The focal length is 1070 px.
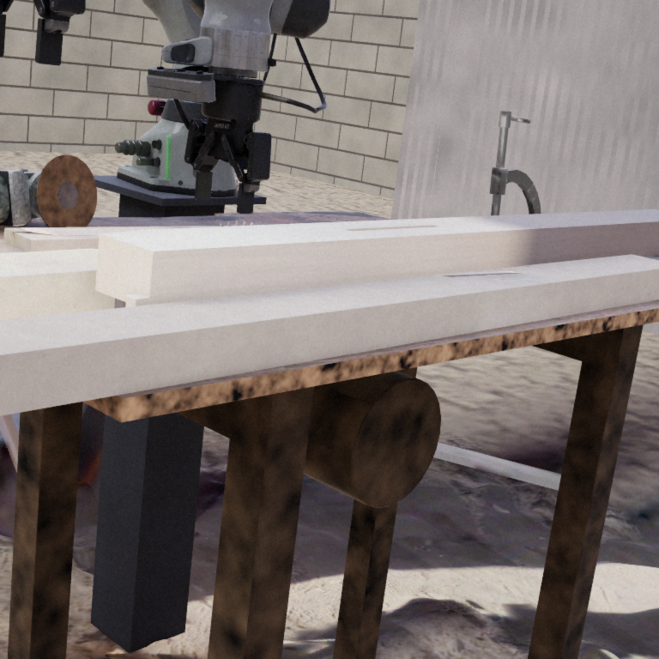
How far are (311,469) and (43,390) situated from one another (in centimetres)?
52.2

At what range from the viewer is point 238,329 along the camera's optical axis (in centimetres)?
82.9

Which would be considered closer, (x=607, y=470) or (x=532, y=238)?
(x=532, y=238)

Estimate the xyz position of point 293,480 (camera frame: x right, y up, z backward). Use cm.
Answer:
(-3.3, -13.5, -95.7)

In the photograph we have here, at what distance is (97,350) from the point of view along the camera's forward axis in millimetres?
735

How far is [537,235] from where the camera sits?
4.199 feet

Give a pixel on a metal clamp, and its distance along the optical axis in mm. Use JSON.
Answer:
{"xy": [516, 175], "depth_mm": 1645}

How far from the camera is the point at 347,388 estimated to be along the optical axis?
1.159 meters

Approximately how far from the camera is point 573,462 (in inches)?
55.44

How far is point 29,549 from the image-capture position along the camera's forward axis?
1220 mm

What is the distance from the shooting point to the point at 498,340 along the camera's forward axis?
1085 mm

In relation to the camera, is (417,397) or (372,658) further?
(372,658)

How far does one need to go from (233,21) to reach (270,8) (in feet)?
0.335

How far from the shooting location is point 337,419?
1.143m

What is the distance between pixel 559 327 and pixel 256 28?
51.8 cm

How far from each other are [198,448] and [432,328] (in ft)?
3.452

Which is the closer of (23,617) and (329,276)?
(329,276)

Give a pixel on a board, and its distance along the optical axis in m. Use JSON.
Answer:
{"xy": [33, 350], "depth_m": 0.697}

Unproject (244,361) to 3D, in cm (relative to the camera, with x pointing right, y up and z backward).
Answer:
(-6.7, -2.5, -84.4)
